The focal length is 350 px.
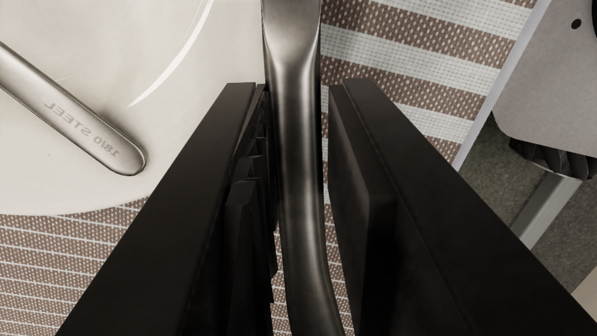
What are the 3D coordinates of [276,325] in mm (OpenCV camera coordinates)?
(-14, 97, 215)

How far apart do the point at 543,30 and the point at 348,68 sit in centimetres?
46.4

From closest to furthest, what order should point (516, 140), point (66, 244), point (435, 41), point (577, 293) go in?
point (435, 41) → point (66, 244) → point (516, 140) → point (577, 293)

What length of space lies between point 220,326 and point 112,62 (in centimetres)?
11.3

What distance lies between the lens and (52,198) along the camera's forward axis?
0.122 meters

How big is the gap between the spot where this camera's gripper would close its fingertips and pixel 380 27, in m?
0.072

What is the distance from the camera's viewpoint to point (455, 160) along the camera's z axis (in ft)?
0.530

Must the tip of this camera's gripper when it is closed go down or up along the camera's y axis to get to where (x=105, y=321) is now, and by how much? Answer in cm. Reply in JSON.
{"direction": "down", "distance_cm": 1.7}

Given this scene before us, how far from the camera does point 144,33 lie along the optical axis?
115 mm

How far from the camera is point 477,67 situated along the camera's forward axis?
0.138 meters

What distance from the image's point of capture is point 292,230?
89mm

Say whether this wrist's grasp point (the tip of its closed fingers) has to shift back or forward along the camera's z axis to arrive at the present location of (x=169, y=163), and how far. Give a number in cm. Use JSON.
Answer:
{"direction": "forward", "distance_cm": 3.2}

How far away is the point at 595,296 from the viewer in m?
1.212

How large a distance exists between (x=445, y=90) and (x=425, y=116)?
0.042 feet

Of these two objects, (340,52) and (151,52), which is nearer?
(151,52)

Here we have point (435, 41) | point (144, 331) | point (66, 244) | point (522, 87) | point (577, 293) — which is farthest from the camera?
point (577, 293)

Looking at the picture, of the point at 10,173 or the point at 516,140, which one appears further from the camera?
the point at 516,140

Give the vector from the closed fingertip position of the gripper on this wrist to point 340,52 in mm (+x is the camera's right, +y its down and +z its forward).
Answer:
(16, -38, 50)

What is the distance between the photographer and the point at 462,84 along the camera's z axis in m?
0.141

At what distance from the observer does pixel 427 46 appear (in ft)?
0.438

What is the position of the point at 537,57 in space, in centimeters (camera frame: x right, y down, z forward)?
(32.7, -15.1, 47.6)

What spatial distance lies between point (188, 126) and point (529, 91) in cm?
54.4

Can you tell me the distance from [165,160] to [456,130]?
0.390 ft

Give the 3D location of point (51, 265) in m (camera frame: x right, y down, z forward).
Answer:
(-0.133, 0.052, 0.187)

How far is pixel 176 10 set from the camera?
0.350ft

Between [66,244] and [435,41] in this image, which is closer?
[435,41]

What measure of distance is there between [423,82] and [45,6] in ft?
0.449
